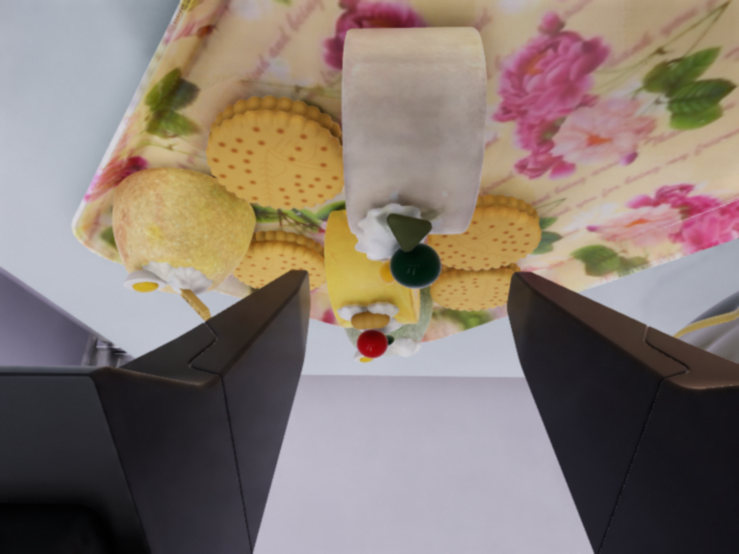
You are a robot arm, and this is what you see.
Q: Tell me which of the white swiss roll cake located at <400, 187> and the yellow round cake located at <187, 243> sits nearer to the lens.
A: The white swiss roll cake.
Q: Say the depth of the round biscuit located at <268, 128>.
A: 147mm.
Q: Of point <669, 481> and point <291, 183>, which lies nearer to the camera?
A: Point <669, 481>.
